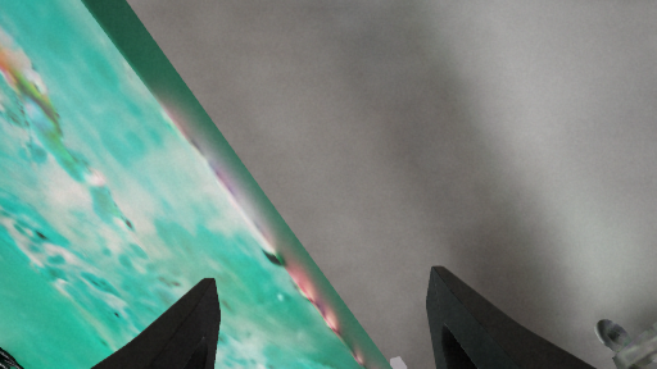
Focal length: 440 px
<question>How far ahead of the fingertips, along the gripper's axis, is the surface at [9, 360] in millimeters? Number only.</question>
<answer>179</answer>
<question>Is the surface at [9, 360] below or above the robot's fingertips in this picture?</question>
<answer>below</answer>
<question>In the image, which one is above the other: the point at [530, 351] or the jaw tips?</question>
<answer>the jaw tips</answer>
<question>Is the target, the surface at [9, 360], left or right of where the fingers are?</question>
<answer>left</answer>
